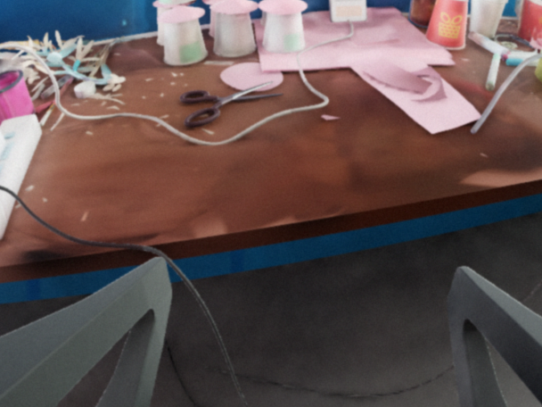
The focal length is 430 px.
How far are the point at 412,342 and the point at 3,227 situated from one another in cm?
100.4

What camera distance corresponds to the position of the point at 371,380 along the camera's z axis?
99.6cm

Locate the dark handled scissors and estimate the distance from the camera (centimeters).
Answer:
[198,123], 49.5 centimeters

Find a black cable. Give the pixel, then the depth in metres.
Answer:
(47, 225), 0.364 metres

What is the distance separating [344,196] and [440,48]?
16.14 inches

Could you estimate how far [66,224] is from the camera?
0.39m

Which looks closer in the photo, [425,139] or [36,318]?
[425,139]

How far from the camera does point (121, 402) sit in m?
0.09

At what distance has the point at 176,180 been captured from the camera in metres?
0.43

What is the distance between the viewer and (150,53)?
67.0 centimetres

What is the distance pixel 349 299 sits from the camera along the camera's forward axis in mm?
1178

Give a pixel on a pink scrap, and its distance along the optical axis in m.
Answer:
(390, 75), 0.571 m

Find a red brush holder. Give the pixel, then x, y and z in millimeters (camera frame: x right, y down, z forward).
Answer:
[529,12], at (500, -373, 673)

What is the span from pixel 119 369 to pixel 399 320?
3.690ft

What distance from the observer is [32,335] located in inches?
2.65

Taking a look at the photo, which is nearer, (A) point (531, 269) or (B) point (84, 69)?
(B) point (84, 69)

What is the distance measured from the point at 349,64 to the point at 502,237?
3.355ft

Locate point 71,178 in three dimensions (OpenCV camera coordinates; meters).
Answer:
(-0.222, -0.027, 0.444)

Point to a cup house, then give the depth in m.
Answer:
(186,51), 0.614 m

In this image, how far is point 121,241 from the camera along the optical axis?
0.38 metres

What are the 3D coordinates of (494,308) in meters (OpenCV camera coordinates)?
(0.048, 0.023, 0.083)

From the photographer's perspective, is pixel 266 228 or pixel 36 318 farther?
pixel 36 318
